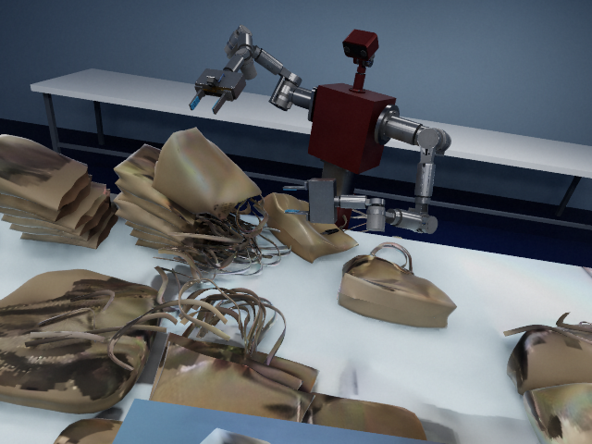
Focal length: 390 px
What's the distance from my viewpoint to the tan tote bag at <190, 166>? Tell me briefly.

The depth is 1.13 m.

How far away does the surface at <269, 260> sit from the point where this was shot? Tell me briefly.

It's roughly 1.43 m from the lens.

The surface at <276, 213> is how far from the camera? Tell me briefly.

That's 1.54 m.

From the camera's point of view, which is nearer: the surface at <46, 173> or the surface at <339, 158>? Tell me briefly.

The closer one is the surface at <46, 173>.

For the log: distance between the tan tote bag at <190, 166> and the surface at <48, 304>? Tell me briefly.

Best guess: 0.52 m.

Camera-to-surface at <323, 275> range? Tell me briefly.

About 1.40 m from the camera.

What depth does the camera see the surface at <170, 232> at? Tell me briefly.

Close to 1.19 m.

